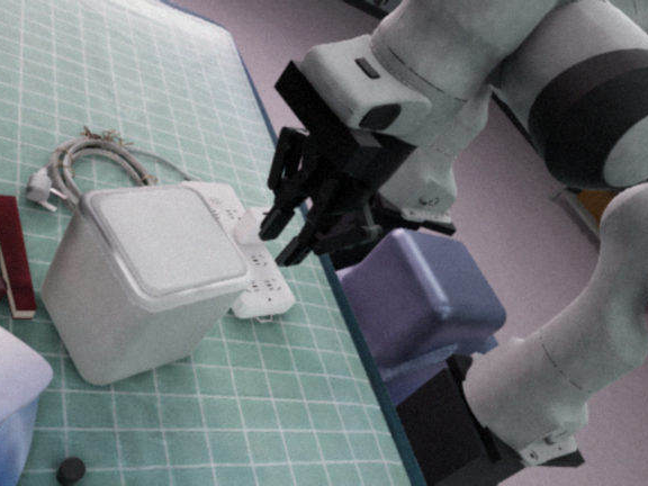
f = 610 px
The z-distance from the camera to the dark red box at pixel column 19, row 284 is 594mm.
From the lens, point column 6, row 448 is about 473mm away.
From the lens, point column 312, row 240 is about 537mm away.
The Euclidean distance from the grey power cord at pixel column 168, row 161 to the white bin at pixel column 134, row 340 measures 412mm.
